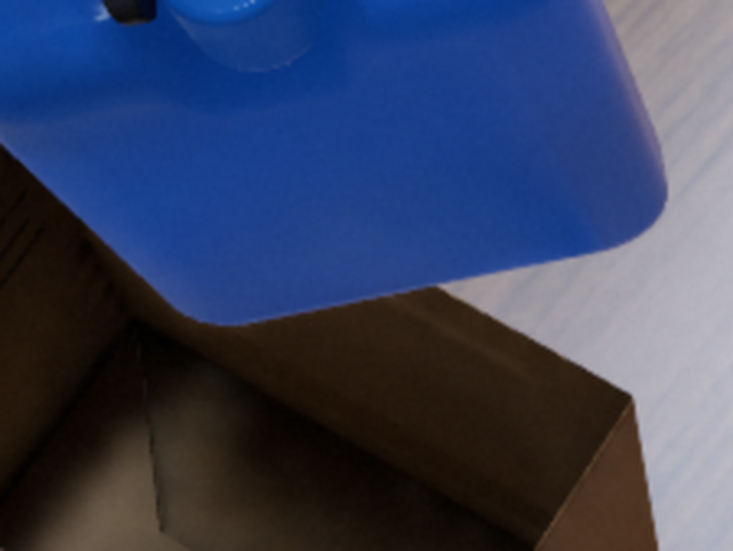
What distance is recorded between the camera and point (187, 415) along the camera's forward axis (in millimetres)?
730

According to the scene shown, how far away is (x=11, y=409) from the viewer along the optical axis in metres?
0.709

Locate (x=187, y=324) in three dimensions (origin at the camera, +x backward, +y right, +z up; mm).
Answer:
(-716, -41, -11)

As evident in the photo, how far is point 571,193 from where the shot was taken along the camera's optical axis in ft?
1.627

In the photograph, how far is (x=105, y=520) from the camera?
0.719m

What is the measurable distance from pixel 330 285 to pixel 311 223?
0.110 ft

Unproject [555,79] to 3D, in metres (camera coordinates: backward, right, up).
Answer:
(-0.449, 0.027, 0.028)

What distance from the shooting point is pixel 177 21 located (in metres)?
0.433

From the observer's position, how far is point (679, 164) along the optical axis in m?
0.742

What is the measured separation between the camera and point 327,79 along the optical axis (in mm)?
436

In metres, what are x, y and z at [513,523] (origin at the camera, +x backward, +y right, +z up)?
(-0.695, 0.033, -0.056)

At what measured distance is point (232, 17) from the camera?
41.5 centimetres

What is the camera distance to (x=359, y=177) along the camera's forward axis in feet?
1.557

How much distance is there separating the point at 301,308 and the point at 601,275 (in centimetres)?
21.0
